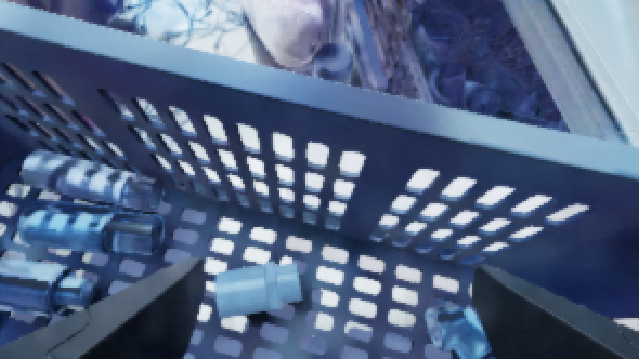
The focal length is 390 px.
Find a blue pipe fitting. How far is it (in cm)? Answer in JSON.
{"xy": [263, 282], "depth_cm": 25.6}
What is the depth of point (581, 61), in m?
0.276
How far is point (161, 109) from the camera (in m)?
0.183
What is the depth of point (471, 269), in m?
0.296
